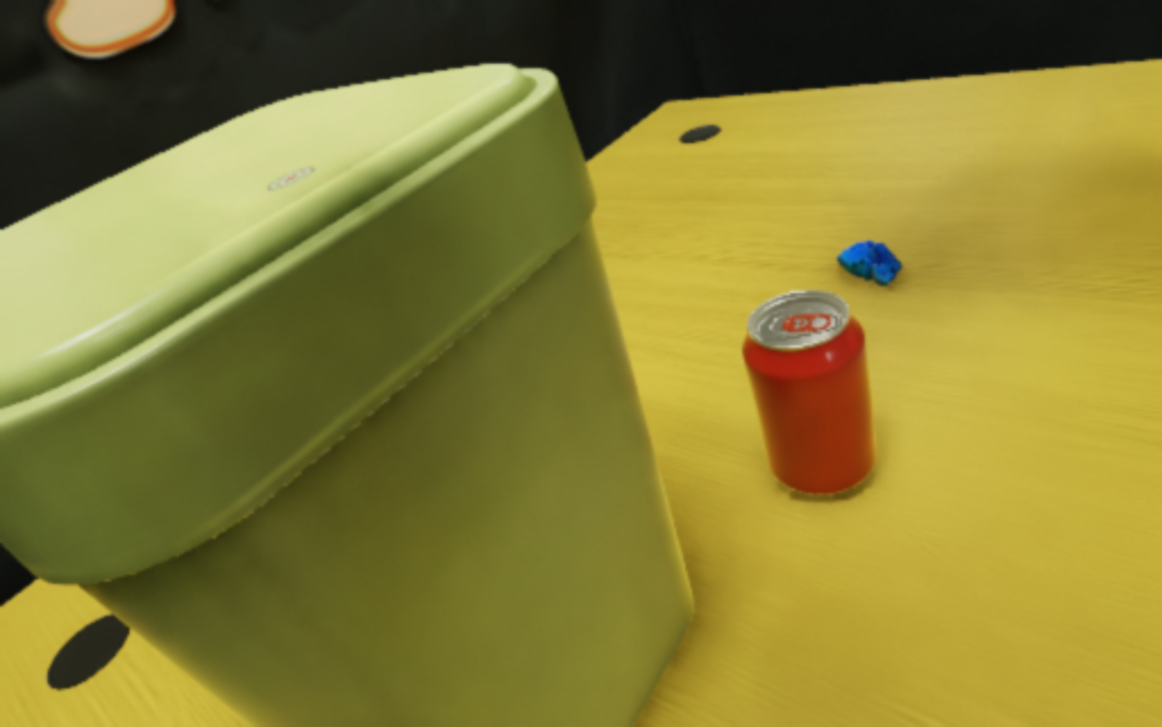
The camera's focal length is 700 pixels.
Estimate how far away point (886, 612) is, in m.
0.355
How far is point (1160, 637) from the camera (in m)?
0.309
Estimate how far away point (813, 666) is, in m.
0.344
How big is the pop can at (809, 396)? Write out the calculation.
Real size ≈ 12.0 cm
Edge pixels: (796, 290), (822, 494)
Size in pixels = √((822 − 796)² + (494 − 290)²) = 206 px
